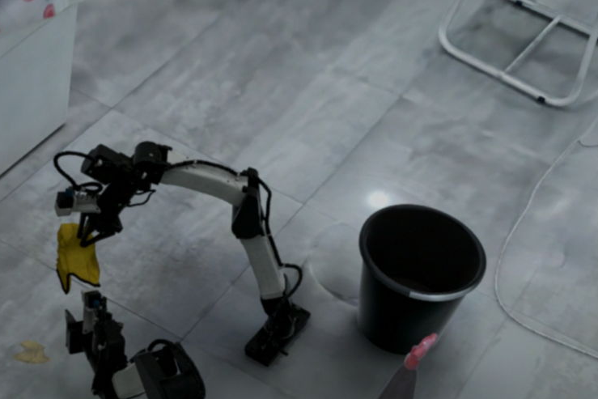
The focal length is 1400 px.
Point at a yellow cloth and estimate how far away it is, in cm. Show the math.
Position in the image: (69, 248)
Edge pixels: (56, 260), (95, 253)
Apparent span = √((95 − 56)² + (260 − 253)²) = 40 px
Real span ≈ 8.6 cm
Depth = focal length × real span / apparent span = 1400 × 8.6 / 40 = 301.0 cm
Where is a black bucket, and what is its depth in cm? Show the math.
Position in the image: (411, 271)
Edge pixels: (361, 278), (481, 281)
Apparent span = √((481 − 361)² + (281 − 278)²) = 120 px
Real span ≈ 27.5 cm
Depth = focal length × real span / apparent span = 1400 × 27.5 / 120 = 320.8 cm
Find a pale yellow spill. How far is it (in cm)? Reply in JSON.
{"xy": [31, 352], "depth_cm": 311.5}
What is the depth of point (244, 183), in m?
2.939
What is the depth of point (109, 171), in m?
2.903
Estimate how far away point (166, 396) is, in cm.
255.8
